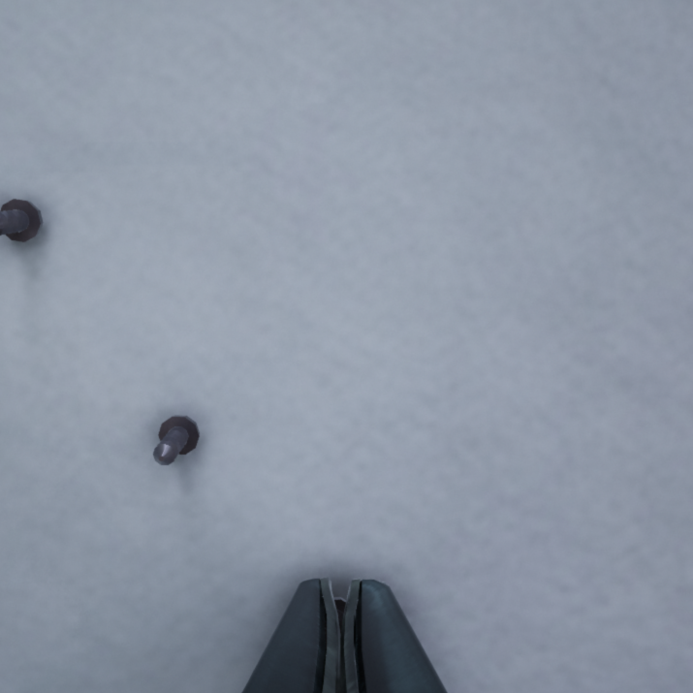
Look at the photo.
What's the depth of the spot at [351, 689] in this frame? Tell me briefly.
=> About 7.0 cm.
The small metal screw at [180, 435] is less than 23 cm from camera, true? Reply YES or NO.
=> YES
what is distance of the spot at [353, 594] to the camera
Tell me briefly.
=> 8.9 cm, roughly.
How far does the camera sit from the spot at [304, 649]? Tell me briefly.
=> Close to 7.7 cm.
